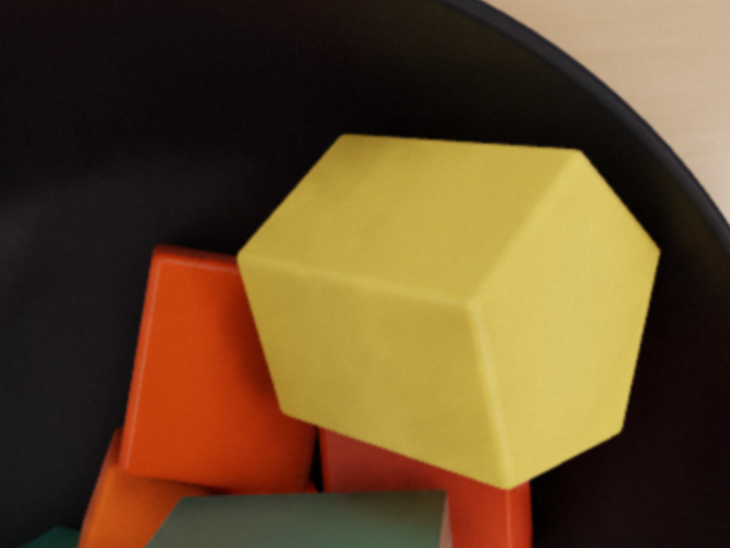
How long would a straight line from the yellow block near 460,353 to the point at 710,388 be?
Options: 32 mm | 52 mm
52 mm
In this picture, how far from the camera is the yellow block near 460,353?
Options: 115 mm | 456 mm | 229 mm | 907 mm
115 mm
What's the z-distance of the point at 234,547 from the camera?
Options: 1222 mm | 586 mm | 135 mm | 281 mm
135 mm
